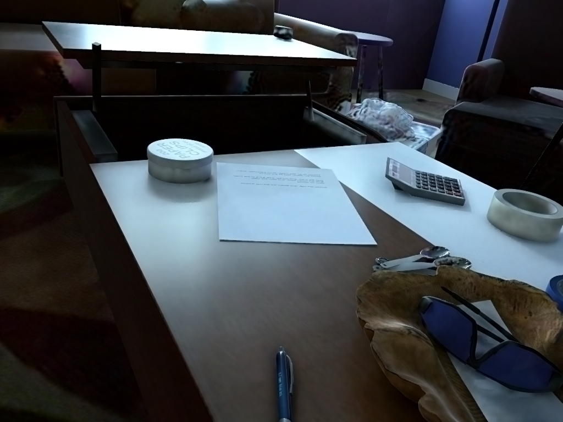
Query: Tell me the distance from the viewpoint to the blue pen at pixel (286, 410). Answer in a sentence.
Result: The blue pen at pixel (286, 410) is at a depth of 378 millimetres.
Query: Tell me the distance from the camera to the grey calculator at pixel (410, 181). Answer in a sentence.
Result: Relative to the camera, the grey calculator at pixel (410, 181) sits at a depth of 848 millimetres.
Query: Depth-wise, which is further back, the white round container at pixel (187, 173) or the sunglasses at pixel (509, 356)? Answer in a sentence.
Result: Looking at the white round container at pixel (187, 173) and the sunglasses at pixel (509, 356), the one further back is the white round container.
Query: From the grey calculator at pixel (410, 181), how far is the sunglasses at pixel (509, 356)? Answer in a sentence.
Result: Taking depth into account, the grey calculator at pixel (410, 181) and the sunglasses at pixel (509, 356) are 467 millimetres apart.
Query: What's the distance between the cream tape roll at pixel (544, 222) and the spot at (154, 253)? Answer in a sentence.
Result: The real-world distance between the cream tape roll at pixel (544, 222) and the spot at (154, 253) is approximately 563 millimetres.
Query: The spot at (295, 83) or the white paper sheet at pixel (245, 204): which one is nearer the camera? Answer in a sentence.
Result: Of the spot at (295, 83) and the white paper sheet at pixel (245, 204), the lower depth value goes to the white paper sheet at pixel (245, 204).
